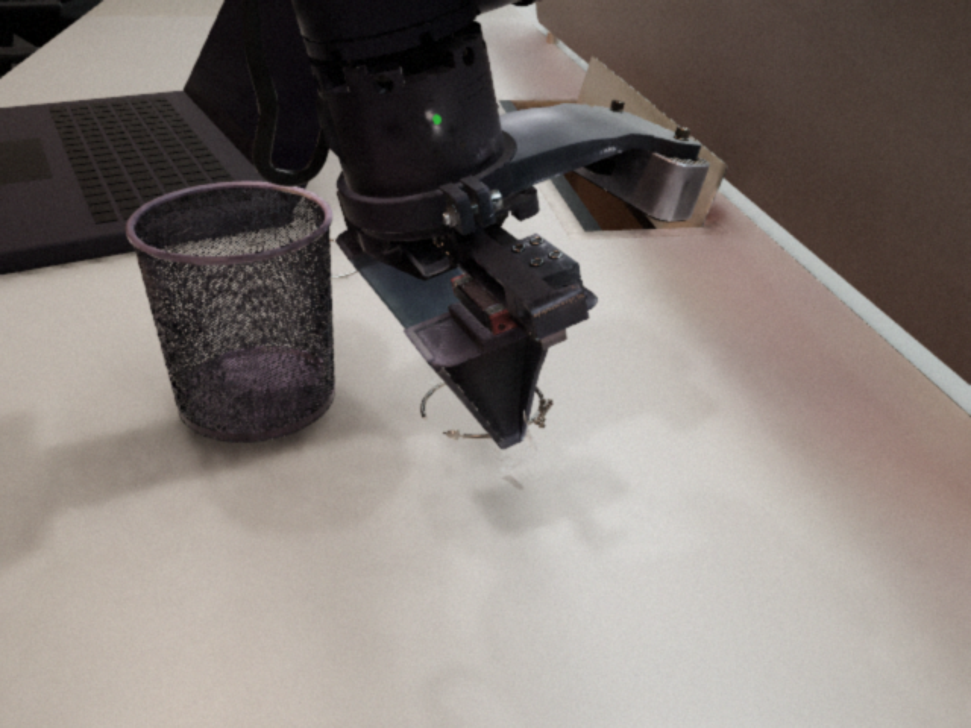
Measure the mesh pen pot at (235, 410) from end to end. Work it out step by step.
Actual size ≈ 13.0 cm
Opposite edges: (228, 182), (233, 442)
Apparent size = √((233 - 228)² + (442 - 182)²) = 260 px
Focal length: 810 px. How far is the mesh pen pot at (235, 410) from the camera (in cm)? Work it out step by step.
Distance = focal length × actual size / apparent size = 810 × 13.0 / 260 = 40.5 cm
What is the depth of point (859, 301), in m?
0.534
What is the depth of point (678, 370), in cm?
45.6
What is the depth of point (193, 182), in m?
0.627
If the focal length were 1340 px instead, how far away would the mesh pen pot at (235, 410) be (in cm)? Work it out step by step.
Distance = focal length × actual size / apparent size = 1340 × 13.0 / 260 = 67.0 cm
